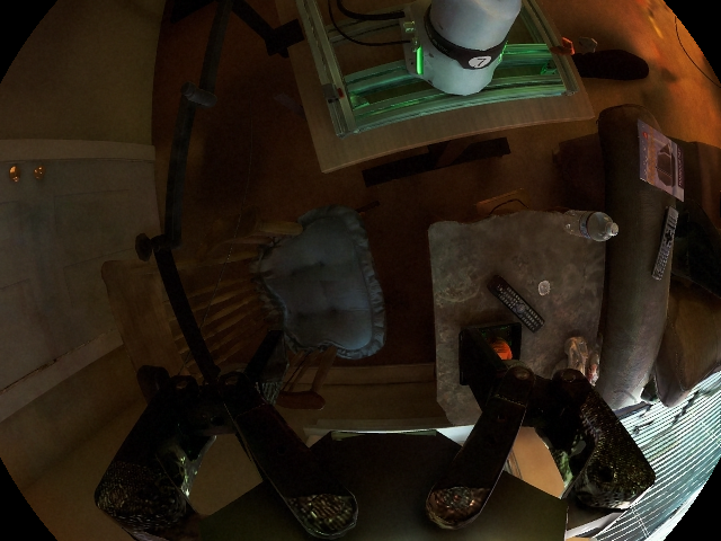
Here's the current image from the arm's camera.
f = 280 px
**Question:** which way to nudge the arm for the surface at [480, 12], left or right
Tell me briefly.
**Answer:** Should be right.

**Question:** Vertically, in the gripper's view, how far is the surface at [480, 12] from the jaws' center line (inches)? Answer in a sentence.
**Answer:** Offset is 10.9 in up.

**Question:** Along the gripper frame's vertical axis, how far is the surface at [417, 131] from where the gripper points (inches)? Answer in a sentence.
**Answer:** It's 7.3 in up.

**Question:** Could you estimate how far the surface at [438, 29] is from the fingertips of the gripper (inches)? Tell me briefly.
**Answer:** Approximately 14.9 in.

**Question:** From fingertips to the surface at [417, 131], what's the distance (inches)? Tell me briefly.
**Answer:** Estimated at 17.6 in.

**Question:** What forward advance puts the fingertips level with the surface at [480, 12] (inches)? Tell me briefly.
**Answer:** Close to 5.0 in.

